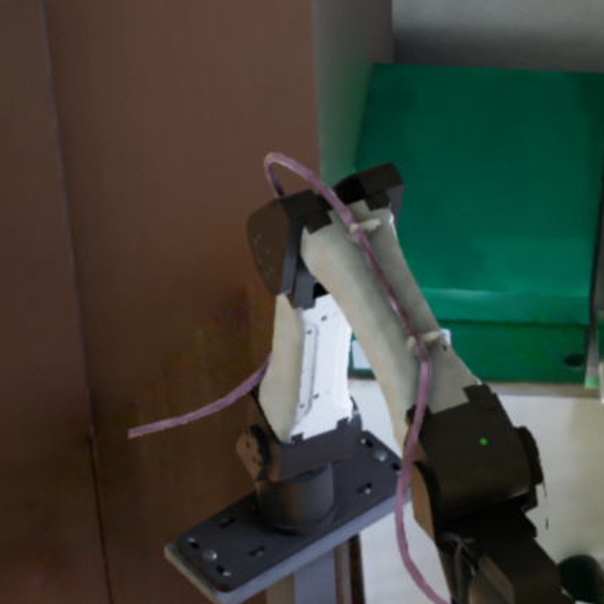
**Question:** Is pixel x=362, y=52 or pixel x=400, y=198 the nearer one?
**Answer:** Pixel x=400, y=198

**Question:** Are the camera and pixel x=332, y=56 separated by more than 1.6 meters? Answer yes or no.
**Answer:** Yes

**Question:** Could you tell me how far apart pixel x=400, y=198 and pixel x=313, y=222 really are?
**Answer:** 0.07 meters

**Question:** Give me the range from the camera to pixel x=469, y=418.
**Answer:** 2.50 meters

